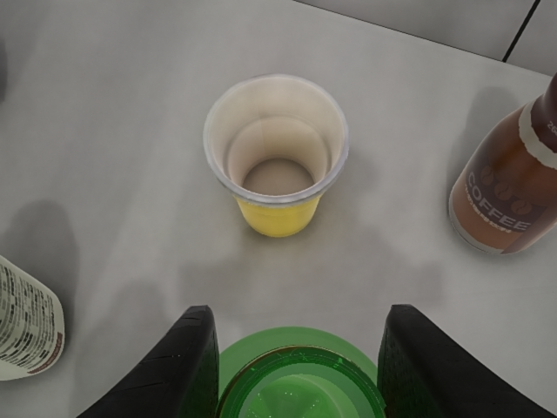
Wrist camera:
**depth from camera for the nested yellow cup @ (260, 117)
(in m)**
Somewhere near 0.336 metres.

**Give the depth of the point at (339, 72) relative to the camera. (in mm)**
418 millimetres or so.

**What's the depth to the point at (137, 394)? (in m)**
It's roughly 0.076 metres from the lens.

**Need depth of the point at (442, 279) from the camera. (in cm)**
That's 36.0 centimetres.

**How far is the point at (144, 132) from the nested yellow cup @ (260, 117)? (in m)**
Close to 0.104 metres.

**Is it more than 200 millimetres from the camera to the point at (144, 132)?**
yes

